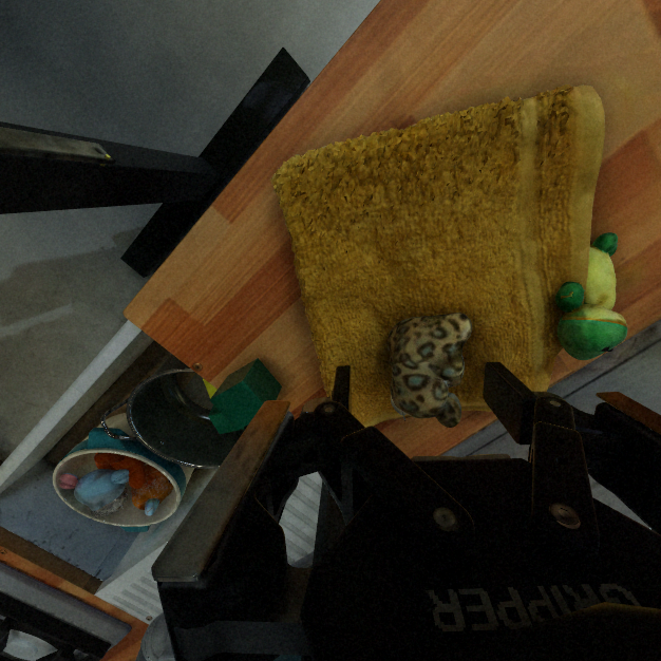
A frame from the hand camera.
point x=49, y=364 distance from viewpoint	103.2 centimeters
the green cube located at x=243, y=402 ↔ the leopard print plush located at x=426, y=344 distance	12.5 centimeters
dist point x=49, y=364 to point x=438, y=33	128.5 centimeters
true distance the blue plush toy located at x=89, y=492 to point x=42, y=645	19.8 centimeters
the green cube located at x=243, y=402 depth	21.2 centimeters
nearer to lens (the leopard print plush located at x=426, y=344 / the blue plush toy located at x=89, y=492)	the leopard print plush
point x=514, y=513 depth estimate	7.2 centimeters
